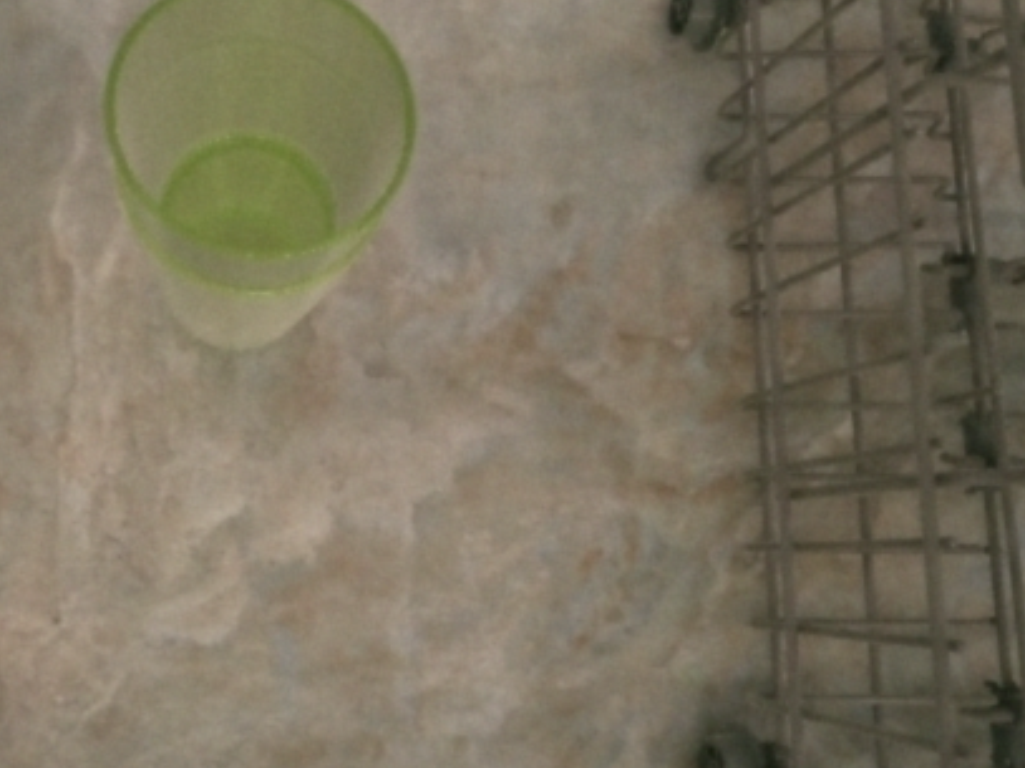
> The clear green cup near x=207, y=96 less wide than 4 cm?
nope
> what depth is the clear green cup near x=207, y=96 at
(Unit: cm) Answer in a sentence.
The distance between the lens and the clear green cup near x=207, y=96 is 36.1 cm.
